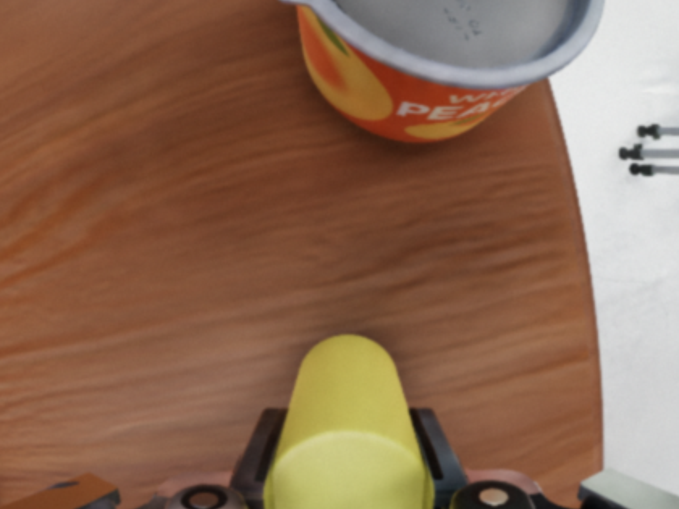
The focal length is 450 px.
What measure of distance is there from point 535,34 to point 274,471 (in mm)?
97

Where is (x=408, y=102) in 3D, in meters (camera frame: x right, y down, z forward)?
(0.014, -0.032, 0.091)

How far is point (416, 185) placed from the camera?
0.427ft

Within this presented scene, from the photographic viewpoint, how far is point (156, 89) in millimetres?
127

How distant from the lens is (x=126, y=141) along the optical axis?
127 mm

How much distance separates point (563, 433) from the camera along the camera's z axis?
13.6 centimetres

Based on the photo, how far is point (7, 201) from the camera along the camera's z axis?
0.127 meters

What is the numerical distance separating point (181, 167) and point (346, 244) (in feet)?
0.178

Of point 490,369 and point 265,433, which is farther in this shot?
point 490,369

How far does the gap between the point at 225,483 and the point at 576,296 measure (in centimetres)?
11.9

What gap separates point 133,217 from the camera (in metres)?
0.129

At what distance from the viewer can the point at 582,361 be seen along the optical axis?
0.441 ft

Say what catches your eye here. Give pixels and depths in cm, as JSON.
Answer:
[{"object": "yellow block", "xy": [325, 472], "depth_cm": 7.2}]

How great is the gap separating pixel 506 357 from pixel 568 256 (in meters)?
0.038

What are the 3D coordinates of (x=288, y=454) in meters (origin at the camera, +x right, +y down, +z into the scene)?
(-0.009, 0.034, 0.072)

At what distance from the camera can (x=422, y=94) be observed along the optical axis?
0.276 ft

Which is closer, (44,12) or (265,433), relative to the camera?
(265,433)
